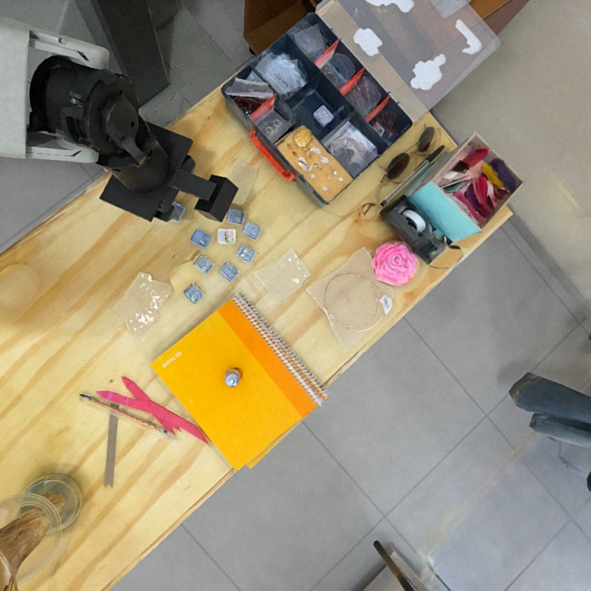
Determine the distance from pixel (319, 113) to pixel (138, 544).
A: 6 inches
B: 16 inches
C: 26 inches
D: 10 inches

C

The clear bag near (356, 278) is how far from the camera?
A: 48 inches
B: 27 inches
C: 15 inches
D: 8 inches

B

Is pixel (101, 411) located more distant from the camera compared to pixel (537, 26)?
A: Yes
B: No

B

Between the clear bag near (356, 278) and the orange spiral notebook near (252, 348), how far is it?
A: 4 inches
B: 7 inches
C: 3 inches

B

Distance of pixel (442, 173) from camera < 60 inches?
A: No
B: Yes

B

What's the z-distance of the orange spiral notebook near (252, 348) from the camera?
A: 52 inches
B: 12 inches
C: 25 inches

C

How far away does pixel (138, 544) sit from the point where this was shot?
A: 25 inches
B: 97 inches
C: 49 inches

A

